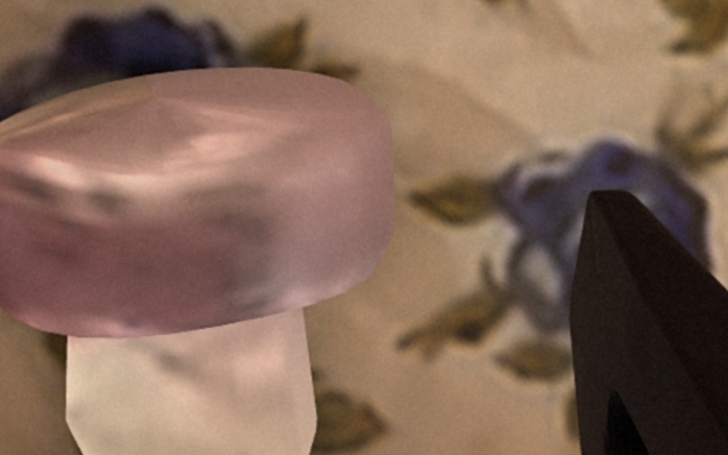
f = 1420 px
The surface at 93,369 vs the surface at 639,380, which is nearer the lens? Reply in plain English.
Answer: The surface at 639,380 is closer to the camera.
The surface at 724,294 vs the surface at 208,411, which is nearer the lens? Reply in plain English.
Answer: The surface at 724,294 is closer to the camera.
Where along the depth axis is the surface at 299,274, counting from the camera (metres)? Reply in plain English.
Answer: The camera is 0.102 m from the surface at 299,274.
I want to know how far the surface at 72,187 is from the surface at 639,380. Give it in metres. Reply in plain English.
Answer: Straight line: 0.040 m.
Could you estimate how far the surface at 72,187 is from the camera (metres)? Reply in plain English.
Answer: It's roughly 0.098 m from the lens.
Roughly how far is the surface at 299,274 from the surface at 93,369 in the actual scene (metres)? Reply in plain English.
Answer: About 0.020 m.
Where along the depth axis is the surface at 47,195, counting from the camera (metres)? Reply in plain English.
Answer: Somewhere near 0.099 m.
